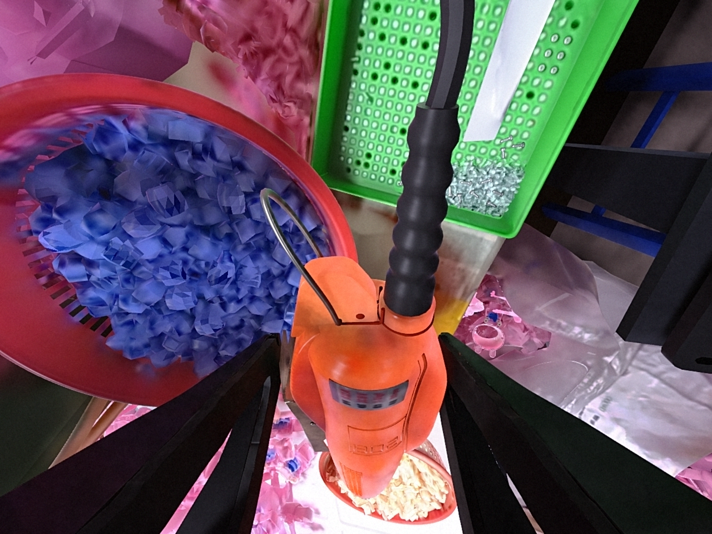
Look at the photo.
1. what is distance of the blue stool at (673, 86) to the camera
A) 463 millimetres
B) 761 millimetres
A
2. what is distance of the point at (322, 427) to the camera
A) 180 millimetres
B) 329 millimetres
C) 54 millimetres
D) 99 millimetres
D
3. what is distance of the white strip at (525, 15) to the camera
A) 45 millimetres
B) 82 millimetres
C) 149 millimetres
C
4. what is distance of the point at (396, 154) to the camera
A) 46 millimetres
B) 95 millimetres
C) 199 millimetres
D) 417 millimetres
C
